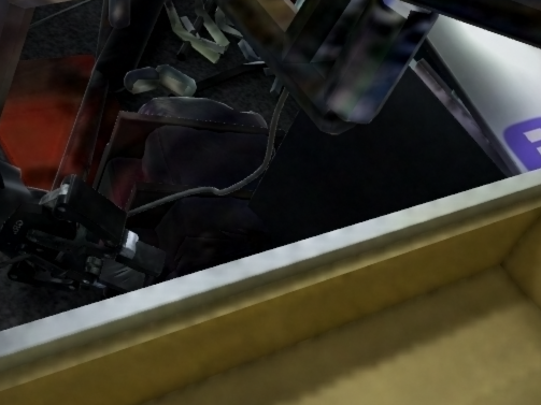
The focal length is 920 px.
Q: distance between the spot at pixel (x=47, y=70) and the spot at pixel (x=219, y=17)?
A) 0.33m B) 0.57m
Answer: B) 0.57m
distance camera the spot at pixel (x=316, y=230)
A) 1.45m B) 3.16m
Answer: A) 1.45m
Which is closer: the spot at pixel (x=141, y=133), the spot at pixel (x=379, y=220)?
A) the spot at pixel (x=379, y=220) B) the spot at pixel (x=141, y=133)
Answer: A) the spot at pixel (x=379, y=220)
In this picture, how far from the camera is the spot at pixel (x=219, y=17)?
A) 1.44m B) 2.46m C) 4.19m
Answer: B) 2.46m
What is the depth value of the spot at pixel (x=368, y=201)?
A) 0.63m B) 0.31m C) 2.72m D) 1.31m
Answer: D) 1.31m
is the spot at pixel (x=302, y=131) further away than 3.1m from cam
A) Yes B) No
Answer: B) No
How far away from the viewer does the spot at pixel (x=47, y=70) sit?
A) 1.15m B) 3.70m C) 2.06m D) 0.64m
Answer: C) 2.06m
